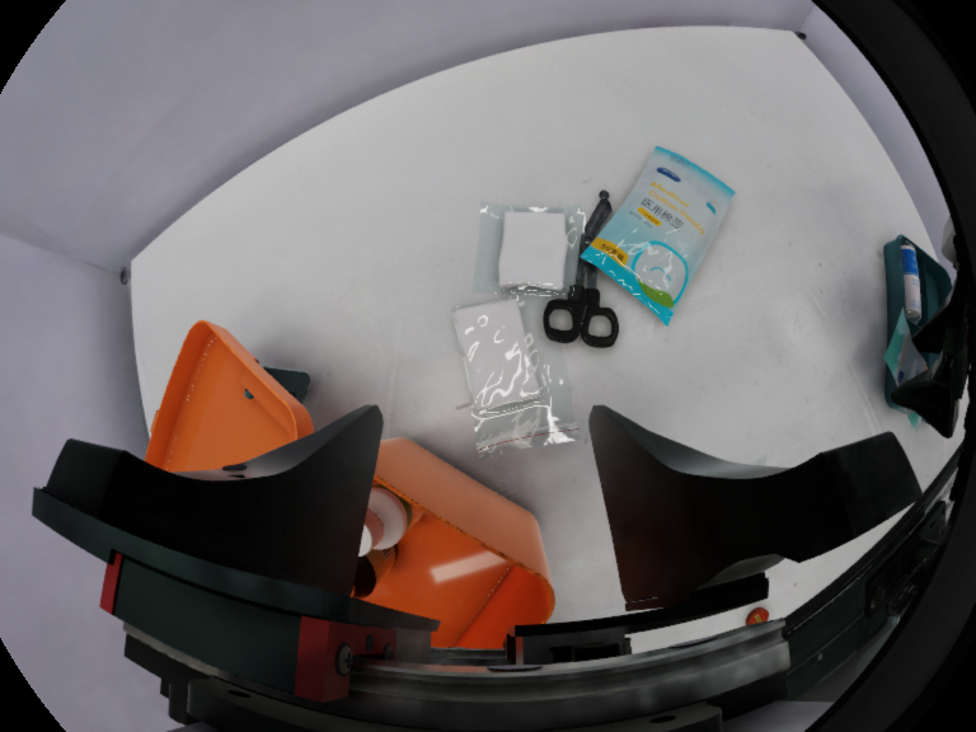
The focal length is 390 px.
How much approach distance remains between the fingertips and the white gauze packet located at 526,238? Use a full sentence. The approach-axis offset between the TCP and the white gauze packet located at 526,238 is 0.195 meters.
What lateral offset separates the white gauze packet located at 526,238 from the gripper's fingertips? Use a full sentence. To line the gripper up with the white gauze packet located at 526,238, it needs to move 0.035 meters right.
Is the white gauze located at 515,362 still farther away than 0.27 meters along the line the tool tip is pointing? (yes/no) No
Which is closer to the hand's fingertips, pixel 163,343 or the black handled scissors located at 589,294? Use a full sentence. Out of pixel 163,343 and the black handled scissors located at 589,294, the TCP is closer to the black handled scissors located at 589,294.
